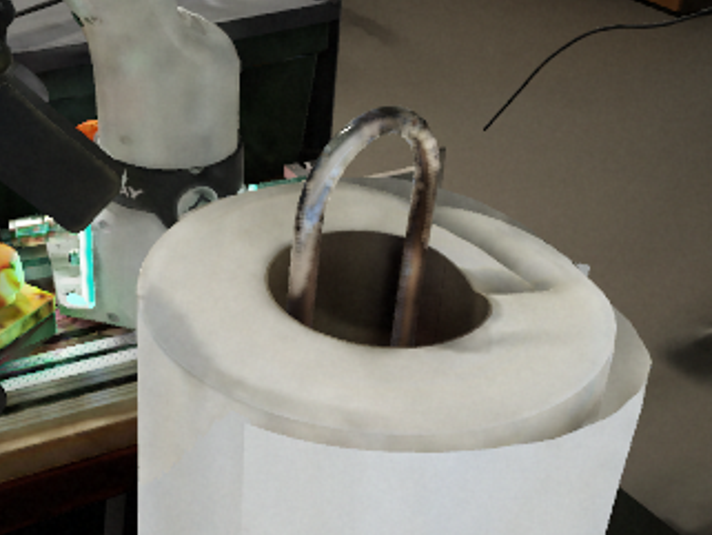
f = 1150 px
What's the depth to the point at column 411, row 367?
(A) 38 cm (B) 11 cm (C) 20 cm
(C)
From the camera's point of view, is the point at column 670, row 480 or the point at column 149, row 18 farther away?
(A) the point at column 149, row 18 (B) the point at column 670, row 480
(B)
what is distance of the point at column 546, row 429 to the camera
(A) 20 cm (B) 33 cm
(A)
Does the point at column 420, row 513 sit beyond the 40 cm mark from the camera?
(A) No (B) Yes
(A)
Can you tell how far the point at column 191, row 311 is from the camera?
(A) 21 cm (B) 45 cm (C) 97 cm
(A)
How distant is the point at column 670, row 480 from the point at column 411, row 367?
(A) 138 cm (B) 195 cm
(B)
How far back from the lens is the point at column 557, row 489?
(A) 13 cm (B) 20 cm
(B)
